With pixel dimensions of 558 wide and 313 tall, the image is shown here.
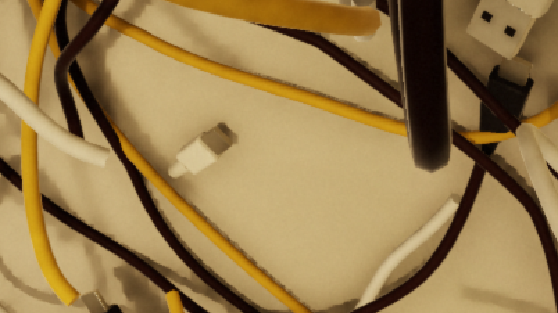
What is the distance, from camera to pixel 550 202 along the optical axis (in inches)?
8.77

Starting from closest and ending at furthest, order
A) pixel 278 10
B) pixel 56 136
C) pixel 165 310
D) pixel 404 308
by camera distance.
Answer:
pixel 278 10 → pixel 56 136 → pixel 404 308 → pixel 165 310

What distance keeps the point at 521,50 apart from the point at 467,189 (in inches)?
1.67

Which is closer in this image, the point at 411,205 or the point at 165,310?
the point at 411,205

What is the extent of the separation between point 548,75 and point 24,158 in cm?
12.3

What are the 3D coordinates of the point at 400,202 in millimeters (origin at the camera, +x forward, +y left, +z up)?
(323, -32, -12)

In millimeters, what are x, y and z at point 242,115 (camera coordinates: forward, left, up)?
(323, 10, 11)

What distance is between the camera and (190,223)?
35.3 cm

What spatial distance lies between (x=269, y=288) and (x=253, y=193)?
32 mm

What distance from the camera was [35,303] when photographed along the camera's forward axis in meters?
0.399

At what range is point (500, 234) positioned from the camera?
1.045ft

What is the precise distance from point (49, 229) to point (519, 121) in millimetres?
156

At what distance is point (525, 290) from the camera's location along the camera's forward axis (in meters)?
0.327

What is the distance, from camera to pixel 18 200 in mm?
371

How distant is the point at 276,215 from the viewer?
340 millimetres

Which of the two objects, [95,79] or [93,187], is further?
[93,187]

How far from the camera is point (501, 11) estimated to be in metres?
0.264
